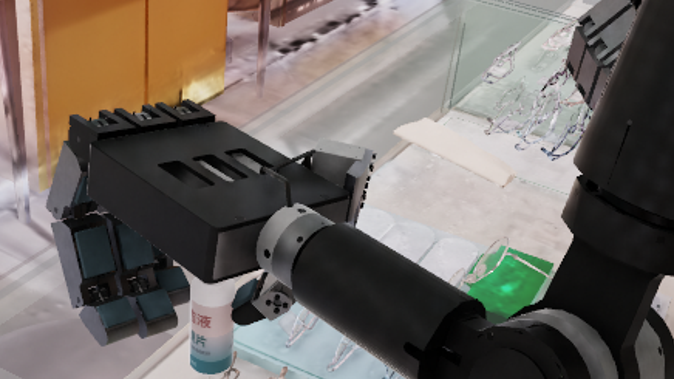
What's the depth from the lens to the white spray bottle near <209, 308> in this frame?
654 mm
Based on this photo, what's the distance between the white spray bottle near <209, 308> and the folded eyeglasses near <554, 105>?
635 mm
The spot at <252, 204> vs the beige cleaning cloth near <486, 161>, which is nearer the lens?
the spot at <252, 204>
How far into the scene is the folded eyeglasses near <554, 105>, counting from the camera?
1153 mm
